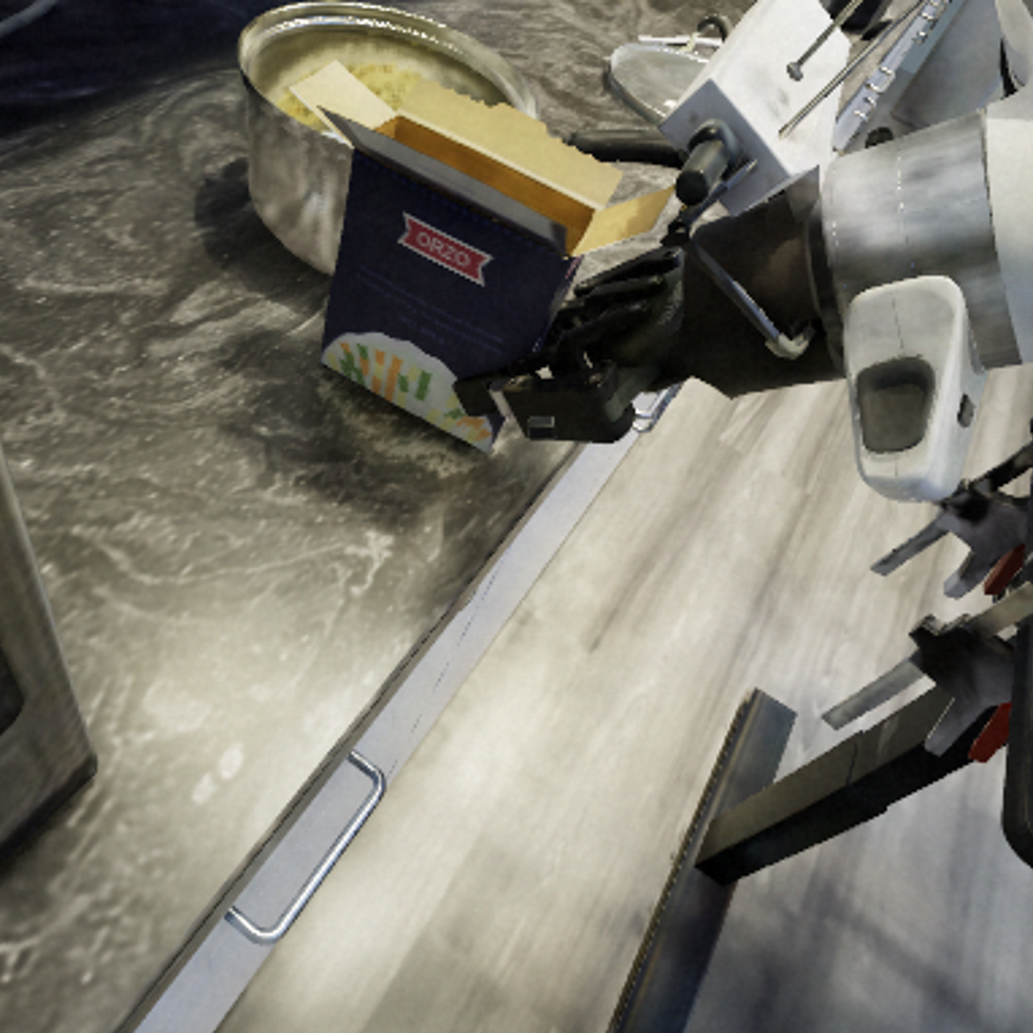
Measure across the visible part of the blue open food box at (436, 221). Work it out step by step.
Physical span ~ 15.5 cm
Edges: (351, 381), (501, 103)
Span in pixels = sqrt((501 - 351)**2 + (381 - 103)**2) = 316 px
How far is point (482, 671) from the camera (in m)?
1.349
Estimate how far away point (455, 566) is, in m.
0.391
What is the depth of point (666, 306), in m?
0.346
